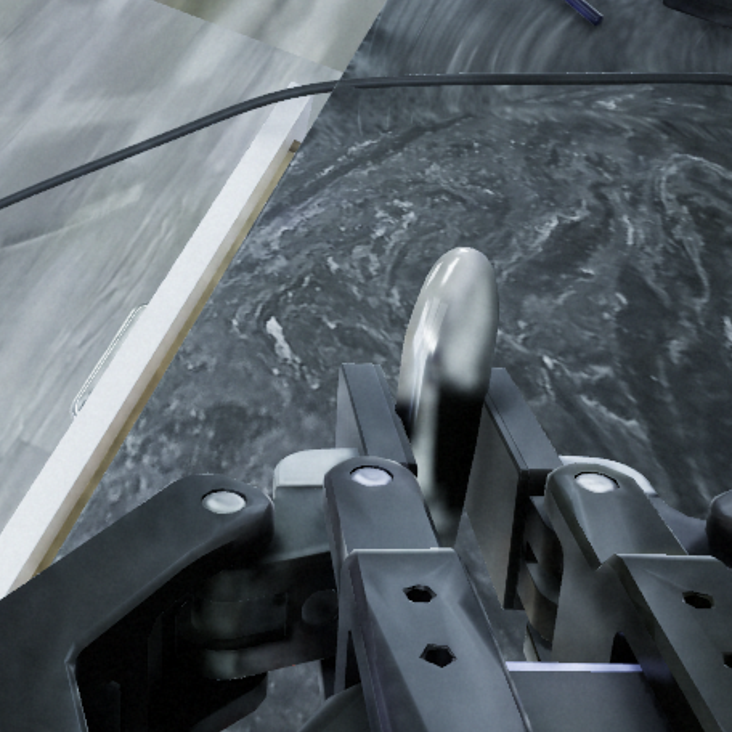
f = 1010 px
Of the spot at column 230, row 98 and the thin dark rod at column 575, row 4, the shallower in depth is the thin dark rod at column 575, row 4.
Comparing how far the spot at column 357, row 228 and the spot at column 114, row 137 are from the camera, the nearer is the spot at column 357, row 228.
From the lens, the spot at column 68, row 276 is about 156 cm away.
